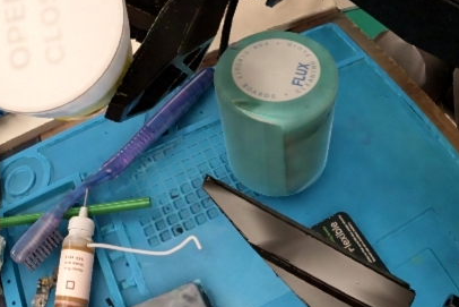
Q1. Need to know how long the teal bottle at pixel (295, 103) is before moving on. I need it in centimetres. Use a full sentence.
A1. The estimated length of the teal bottle at pixel (295, 103) is 9 centimeters.

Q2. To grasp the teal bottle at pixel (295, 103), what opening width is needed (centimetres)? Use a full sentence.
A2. A grasp on the teal bottle at pixel (295, 103) requires a jaw opening of about 6 centimeters.

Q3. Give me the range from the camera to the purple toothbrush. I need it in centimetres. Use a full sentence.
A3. The purple toothbrush sits 23 centimeters from the camera.

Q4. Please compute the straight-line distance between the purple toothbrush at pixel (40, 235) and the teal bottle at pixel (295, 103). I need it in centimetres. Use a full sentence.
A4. Measured point to point, the purple toothbrush at pixel (40, 235) and the teal bottle at pixel (295, 103) are 16 centimeters apart.

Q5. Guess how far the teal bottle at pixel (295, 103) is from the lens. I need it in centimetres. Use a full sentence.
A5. The depth of the teal bottle at pixel (295, 103) is 19 centimeters.

